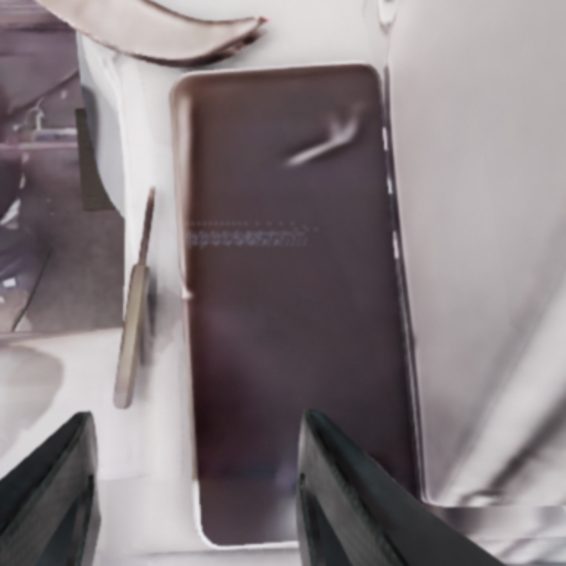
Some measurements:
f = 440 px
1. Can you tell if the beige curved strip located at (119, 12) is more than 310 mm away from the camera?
Nope
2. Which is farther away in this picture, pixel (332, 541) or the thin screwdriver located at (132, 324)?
thin screwdriver located at (132, 324)
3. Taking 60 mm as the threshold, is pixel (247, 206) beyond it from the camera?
Yep
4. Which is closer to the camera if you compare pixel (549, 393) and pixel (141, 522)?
pixel (549, 393)
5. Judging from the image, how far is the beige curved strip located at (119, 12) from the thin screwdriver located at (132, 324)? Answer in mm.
113
